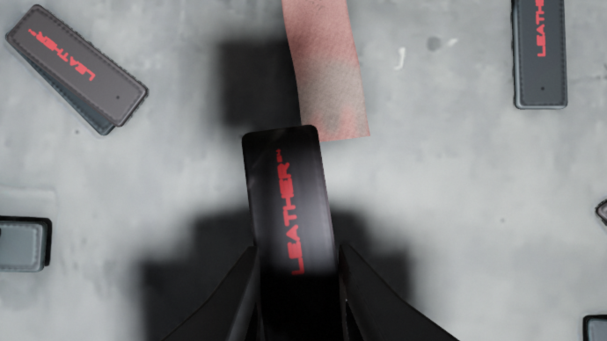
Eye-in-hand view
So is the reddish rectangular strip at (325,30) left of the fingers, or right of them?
Confirmed: right.

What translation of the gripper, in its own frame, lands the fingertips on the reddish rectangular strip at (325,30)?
Shift 0.013 m right, 0.044 m up and 0.095 m forward.

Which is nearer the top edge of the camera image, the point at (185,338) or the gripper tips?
The gripper tips are closer to the top edge than the point at (185,338).

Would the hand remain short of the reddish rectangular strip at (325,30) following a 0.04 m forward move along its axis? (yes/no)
yes

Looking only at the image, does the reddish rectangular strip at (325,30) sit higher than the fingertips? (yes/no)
Yes.

